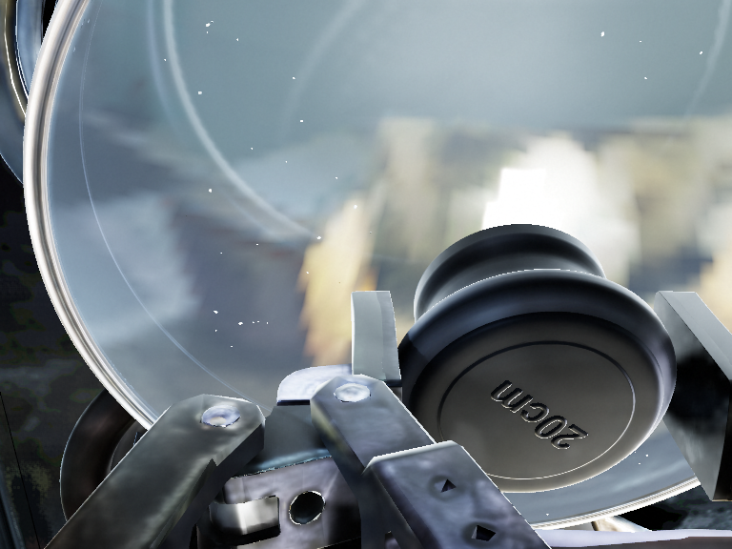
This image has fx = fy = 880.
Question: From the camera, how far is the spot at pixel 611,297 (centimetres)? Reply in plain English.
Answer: I'd estimate 14.2 cm.

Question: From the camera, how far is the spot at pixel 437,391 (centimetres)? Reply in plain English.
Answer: Looks like 14.9 cm.

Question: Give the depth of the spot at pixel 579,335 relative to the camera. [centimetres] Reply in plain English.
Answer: The camera is 14.2 cm from the spot at pixel 579,335.

